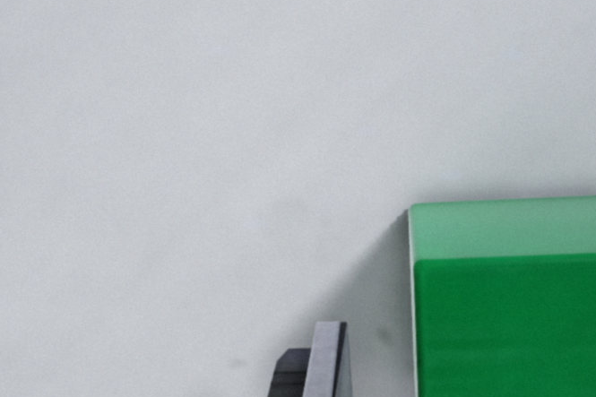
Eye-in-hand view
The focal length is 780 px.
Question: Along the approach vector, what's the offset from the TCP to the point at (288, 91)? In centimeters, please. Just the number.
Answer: 3.8

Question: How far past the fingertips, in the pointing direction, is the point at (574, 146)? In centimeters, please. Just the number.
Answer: 3.8

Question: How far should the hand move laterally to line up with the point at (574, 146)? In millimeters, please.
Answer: 14 to the right

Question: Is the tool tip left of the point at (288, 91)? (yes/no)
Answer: no

